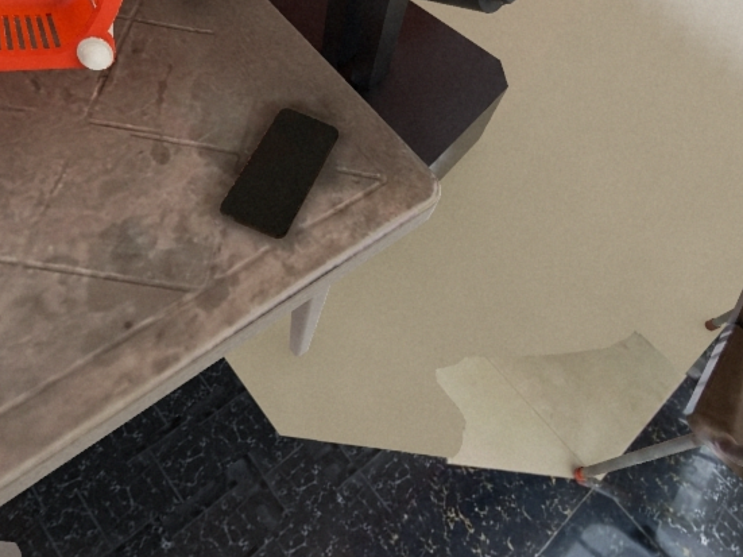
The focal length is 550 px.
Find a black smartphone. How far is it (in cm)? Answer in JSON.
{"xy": [310, 142], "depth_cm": 63.0}
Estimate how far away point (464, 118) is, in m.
1.292
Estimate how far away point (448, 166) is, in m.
1.415
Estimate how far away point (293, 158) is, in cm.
61.6
